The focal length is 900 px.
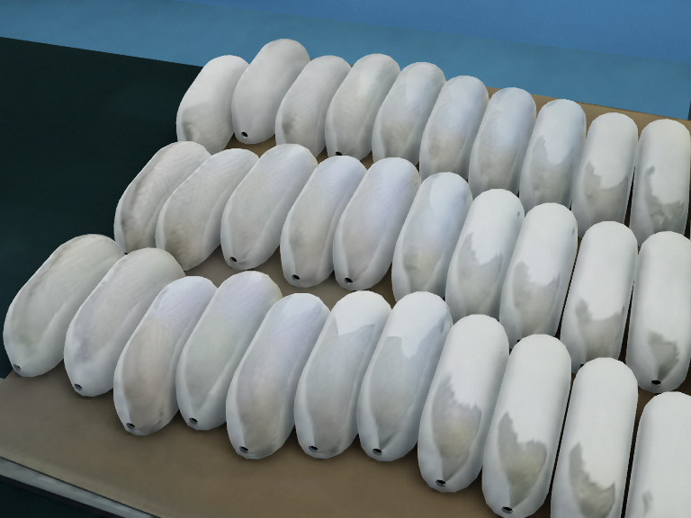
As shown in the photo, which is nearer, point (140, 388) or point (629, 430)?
point (629, 430)

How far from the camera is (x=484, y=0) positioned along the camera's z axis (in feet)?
6.848

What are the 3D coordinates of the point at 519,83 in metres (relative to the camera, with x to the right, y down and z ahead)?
(0.361, -0.365, 1.854)

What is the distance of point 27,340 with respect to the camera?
506mm

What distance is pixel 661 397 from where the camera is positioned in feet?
1.367

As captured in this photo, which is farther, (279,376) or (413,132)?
(413,132)

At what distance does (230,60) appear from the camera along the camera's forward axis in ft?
2.138

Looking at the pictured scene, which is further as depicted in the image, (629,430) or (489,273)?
(489,273)

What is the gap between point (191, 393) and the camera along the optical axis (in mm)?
465

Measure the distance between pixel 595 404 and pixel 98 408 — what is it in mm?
265

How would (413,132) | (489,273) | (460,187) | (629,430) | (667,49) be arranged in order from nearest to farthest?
(629,430)
(489,273)
(460,187)
(413,132)
(667,49)

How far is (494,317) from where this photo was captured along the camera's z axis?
494mm

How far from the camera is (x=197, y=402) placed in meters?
0.466

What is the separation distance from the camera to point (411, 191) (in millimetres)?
551

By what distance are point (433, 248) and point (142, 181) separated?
0.629 feet

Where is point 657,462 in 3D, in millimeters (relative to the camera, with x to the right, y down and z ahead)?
(136, 89, 386)

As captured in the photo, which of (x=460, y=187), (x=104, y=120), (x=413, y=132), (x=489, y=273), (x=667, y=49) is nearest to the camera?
(x=489, y=273)

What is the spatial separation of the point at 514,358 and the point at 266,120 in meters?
0.278

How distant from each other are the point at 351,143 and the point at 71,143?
21.9 centimetres

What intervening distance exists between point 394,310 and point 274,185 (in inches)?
5.07

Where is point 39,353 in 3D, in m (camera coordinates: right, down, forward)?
(-0.171, 0.053, 0.511)

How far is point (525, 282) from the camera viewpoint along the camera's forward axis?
1.546ft

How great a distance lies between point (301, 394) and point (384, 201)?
5.34 inches
